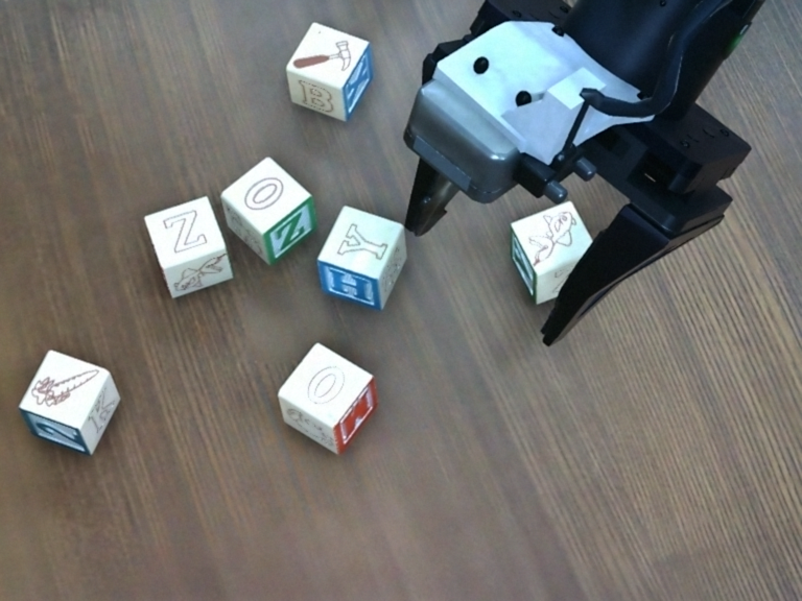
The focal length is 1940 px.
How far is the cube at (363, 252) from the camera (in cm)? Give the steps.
Actual span ≈ 4.2 cm
Edges: (348, 300), (376, 216)
Apparent span = √((376 - 348)² + (300 - 216)²) = 89 px
Depth = focal length · actual span / apparent span = 1940 · 4.2 / 89 = 91.6 cm
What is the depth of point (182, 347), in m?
0.881
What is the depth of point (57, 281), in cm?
90.1
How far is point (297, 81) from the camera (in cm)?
92.3
